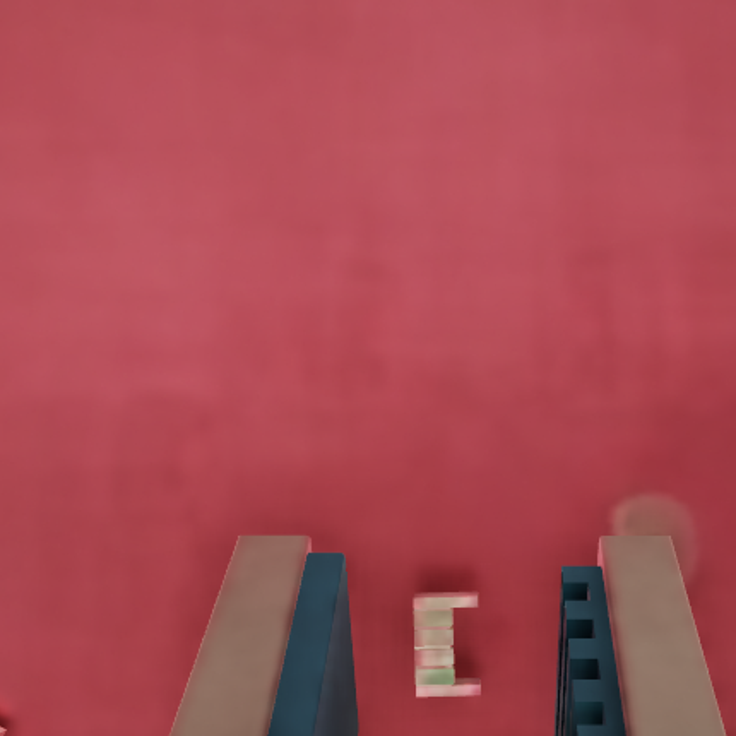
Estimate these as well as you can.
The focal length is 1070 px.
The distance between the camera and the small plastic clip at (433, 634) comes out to 12 cm.
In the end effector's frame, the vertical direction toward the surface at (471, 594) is down.
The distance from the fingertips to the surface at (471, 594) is 3 cm.
